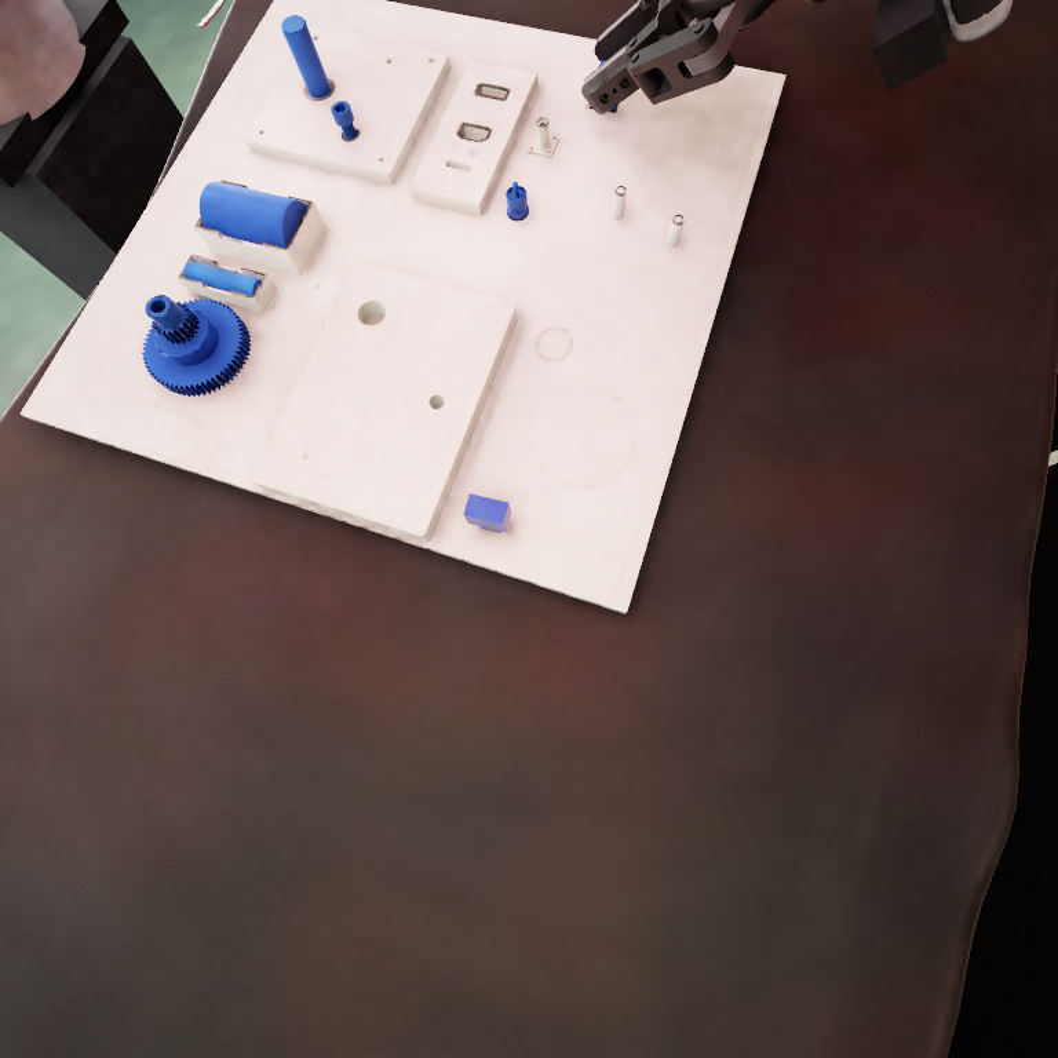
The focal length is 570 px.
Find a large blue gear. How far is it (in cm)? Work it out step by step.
Pixel: (212, 360)
Edges: (154, 380), (240, 318)
Apparent size = sqrt((240 - 154)**2 + (380 - 318)**2) = 106 px
Real size ~ 6.2 cm
Depth = focal length * real size / apparent size = 570 * 6.2 / 106 = 33.3 cm
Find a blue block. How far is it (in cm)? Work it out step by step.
Pixel: (499, 510)
Edges: (464, 508), (509, 518)
Apparent size = sqrt((509 - 464)**2 + (518 - 508)**2) = 46 px
Real size ~ 2.3 cm
Depth = focal length * real size / apparent size = 570 * 2.3 / 46 = 28.5 cm
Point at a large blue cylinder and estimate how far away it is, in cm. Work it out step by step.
Pixel: (219, 200)
Edges: (200, 204), (297, 226)
Apparent size = sqrt((297 - 200)**2 + (226 - 204)**2) = 99 px
Real size ~ 5.9 cm
Depth = focal length * real size / apparent size = 570 * 5.9 / 99 = 34.0 cm
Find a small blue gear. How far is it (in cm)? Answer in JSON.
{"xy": [160, 310], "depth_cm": 32.5}
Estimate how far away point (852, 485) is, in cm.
31.7
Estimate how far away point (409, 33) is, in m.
0.421
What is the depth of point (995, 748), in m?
0.272
